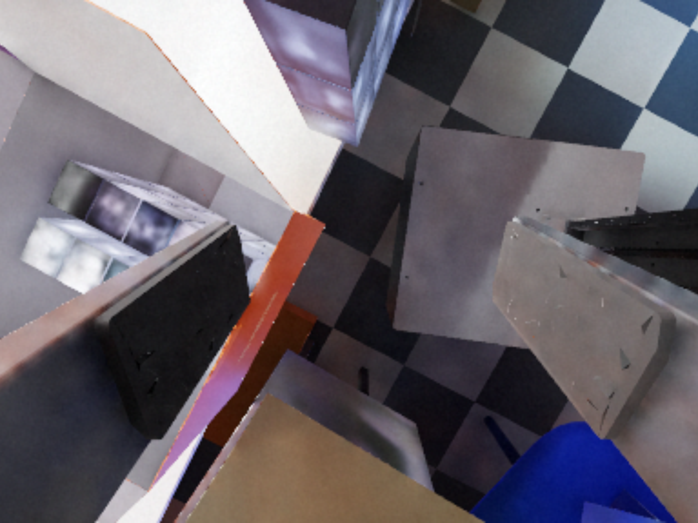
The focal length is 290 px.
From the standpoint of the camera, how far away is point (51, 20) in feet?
0.42

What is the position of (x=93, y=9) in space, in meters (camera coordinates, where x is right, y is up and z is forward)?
(-0.085, 0.084, 0.101)

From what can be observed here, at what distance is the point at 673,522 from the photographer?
630 mm

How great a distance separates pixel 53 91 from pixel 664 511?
1238 mm

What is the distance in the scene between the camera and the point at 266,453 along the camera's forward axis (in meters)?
0.28

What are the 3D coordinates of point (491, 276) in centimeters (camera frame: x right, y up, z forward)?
(38.0, -4.2, 75.9)

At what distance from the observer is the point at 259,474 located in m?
0.27

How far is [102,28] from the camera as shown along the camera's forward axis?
11.0 cm

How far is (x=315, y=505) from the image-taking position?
0.883 feet

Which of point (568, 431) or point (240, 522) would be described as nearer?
point (240, 522)

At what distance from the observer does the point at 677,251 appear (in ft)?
1.45

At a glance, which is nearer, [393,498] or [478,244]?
[393,498]

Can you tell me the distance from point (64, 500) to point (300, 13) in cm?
14.2

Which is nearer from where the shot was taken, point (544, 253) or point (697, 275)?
point (544, 253)

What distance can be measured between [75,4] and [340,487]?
0.37m

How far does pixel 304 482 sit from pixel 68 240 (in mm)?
308

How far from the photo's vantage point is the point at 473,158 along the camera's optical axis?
744mm

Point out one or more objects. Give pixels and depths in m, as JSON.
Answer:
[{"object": "pack", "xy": [79, 187], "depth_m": 0.268}]
